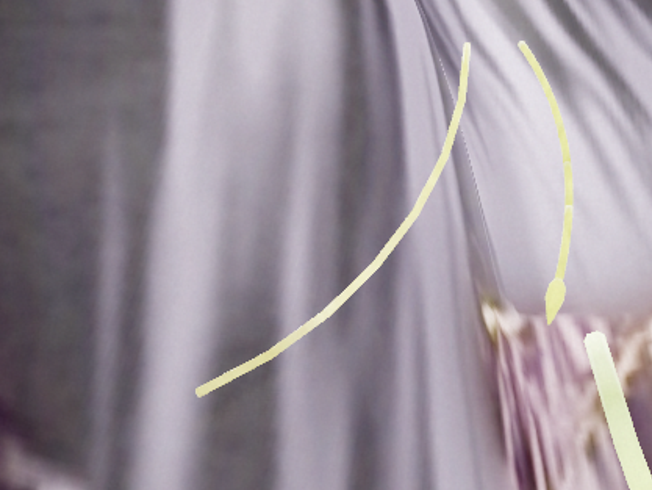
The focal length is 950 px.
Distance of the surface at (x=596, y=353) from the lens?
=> 0.327 meters
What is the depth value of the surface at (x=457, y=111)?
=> 0.283 meters
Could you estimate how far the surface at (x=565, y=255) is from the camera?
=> 0.364 meters
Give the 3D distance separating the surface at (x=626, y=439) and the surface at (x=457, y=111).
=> 0.117 meters
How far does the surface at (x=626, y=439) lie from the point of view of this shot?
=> 0.303 meters
